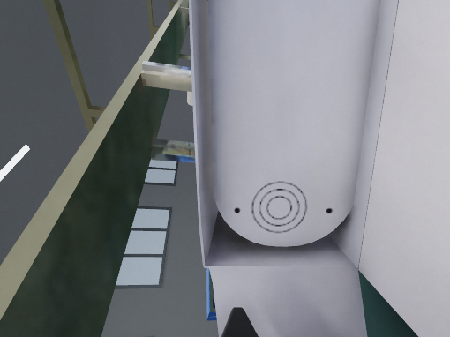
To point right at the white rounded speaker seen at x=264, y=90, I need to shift 0.5 inches to the right and 3.8 inches up.
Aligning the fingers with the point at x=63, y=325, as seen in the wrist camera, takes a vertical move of 7.8 inches down.
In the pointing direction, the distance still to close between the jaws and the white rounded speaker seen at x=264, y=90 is 1.4 inches.
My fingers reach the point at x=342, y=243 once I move 2.5 inches to the right, 0.5 inches up and 1.7 inches forward.
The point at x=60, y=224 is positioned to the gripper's left.
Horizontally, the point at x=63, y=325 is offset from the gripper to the left.
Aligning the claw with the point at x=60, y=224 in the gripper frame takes 9.2 inches to the left and 1.7 inches down.
